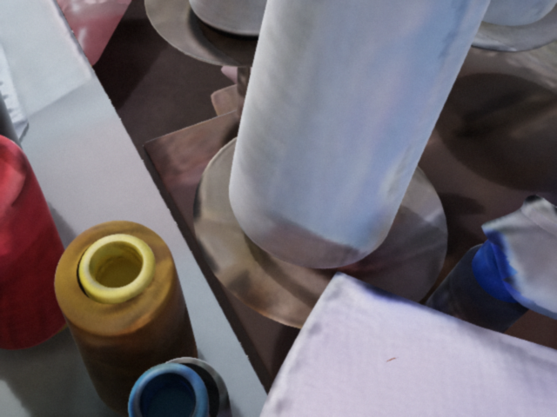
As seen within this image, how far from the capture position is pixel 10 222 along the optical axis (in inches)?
7.47

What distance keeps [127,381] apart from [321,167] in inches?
4.41

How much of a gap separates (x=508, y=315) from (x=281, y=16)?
116 millimetres

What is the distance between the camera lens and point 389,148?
0.16 metres

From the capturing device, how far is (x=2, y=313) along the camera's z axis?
0.23m

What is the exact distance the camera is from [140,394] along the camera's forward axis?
0.15 m

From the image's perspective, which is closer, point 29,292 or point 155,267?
point 155,267

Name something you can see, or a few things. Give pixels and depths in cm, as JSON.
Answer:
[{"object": "gold thread cone", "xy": [115, 289], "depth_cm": 17.3}]

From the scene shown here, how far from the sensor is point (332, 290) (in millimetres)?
177

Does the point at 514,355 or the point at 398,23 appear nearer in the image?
the point at 398,23

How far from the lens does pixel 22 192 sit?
0.19 metres

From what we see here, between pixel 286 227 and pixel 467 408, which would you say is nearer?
pixel 467 408

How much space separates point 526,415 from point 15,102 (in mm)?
336

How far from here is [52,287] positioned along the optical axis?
23.7 cm

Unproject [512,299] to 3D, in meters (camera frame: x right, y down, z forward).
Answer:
(0.074, 0.029, 0.172)

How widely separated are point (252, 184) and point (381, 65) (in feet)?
0.22

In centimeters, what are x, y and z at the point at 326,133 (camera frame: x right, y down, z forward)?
(1.3, -2.1, 15.2)

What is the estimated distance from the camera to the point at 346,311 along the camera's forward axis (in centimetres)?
16.9
